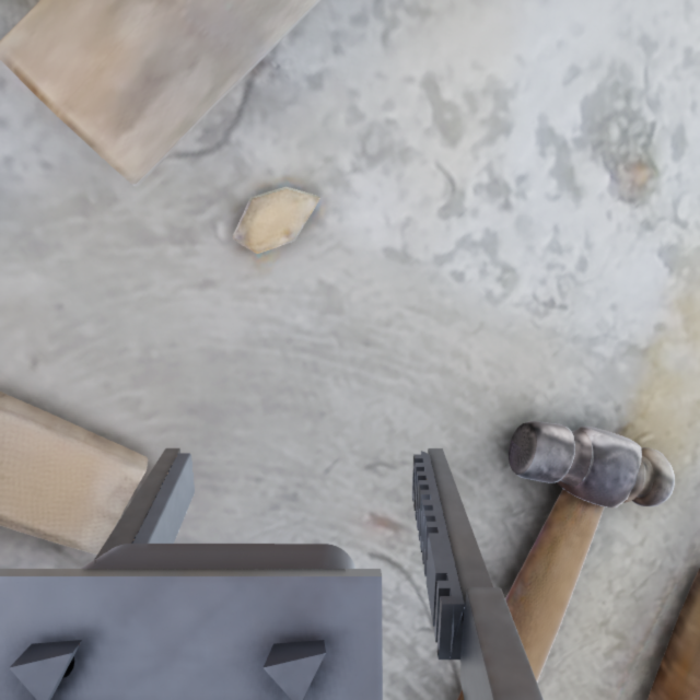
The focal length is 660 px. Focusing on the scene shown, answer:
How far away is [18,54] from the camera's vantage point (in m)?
0.20

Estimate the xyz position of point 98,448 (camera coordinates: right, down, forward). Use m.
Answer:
(-0.095, 0.037, 0.247)

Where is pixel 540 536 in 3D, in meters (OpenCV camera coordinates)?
(0.089, 0.087, 0.305)

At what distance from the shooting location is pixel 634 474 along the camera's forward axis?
0.953ft

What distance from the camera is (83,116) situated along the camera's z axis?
0.21 metres

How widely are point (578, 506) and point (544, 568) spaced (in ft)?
0.11

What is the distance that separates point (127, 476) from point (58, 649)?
0.729 ft

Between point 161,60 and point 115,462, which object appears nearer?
point 161,60

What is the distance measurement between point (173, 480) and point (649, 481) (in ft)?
0.76

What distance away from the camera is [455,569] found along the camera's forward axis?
4.70 inches

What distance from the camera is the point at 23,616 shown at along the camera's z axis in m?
0.04

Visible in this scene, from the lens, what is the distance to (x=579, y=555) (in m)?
0.30

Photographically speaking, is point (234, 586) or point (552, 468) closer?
point (234, 586)

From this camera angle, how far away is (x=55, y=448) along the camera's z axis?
242mm

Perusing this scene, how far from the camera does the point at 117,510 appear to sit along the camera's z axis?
253 mm

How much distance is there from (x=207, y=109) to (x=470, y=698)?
20.5cm
